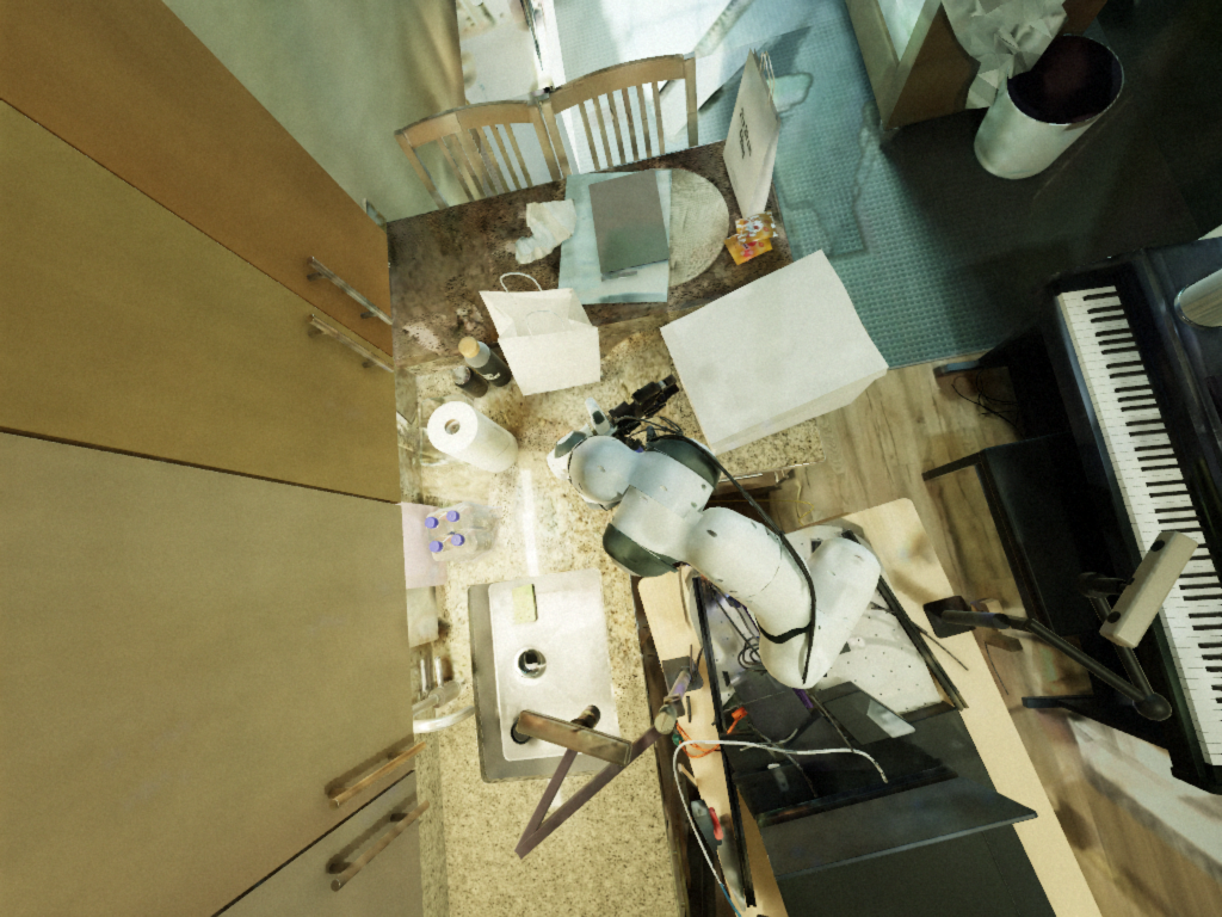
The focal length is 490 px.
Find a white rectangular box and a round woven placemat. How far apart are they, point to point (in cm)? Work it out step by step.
White rectangular box: pixel (789, 355), depth ≈ 110.5 cm
Round woven placemat: pixel (698, 213), depth ≈ 139.5 cm
Gap in the image plane ≈ 48.6 cm
Depth gap = 139.5 - 110.5 = 29.0 cm
Total distance = sqrt(gap in the image plane^2 + depth gap^2) = sqrt(48.6^2 + 29.0^2) = 56.6 cm
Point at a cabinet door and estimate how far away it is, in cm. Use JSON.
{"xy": [71, 75], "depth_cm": 46.4}
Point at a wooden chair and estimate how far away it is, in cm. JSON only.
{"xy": [477, 116], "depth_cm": 151.4}
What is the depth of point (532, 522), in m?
1.43
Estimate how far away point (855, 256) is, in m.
2.29
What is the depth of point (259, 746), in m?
0.53
